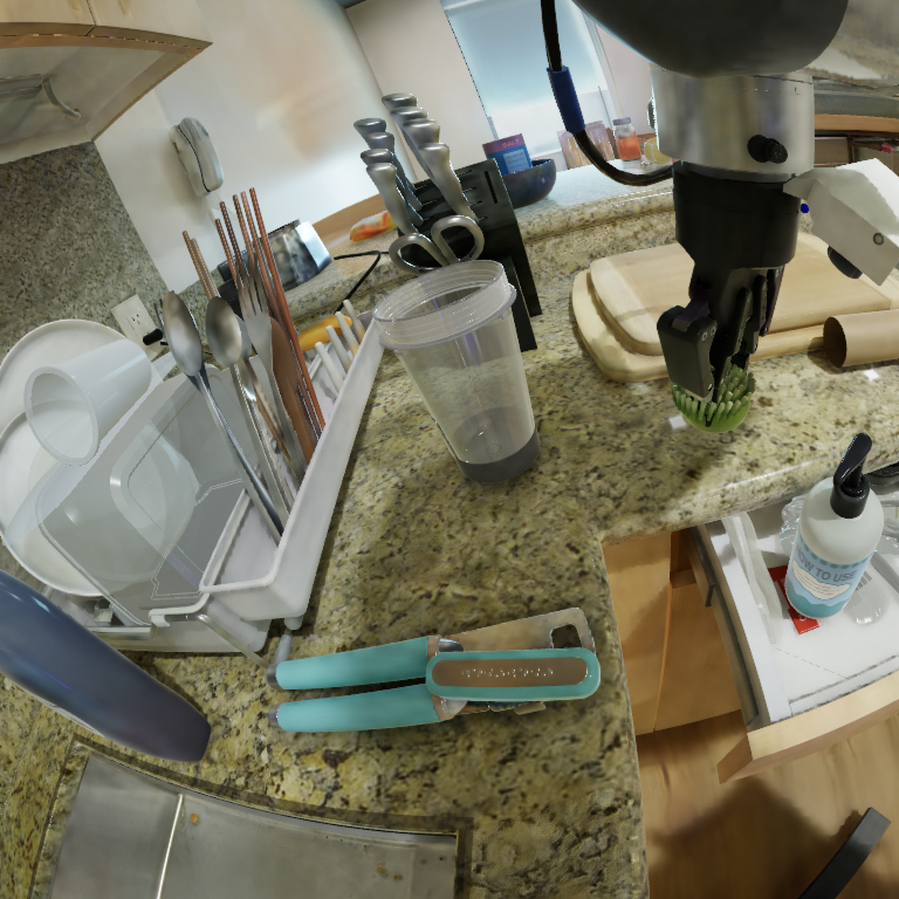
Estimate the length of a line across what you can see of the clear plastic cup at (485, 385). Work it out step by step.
Real size ≈ 17.6 cm
Endpoints: (424, 274), (529, 465)
Size in the image = sqrt((529 - 424)^2 + (465 - 274)^2) = 218 px
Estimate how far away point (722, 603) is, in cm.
30.6
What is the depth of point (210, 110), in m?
0.874
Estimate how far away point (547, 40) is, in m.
0.119
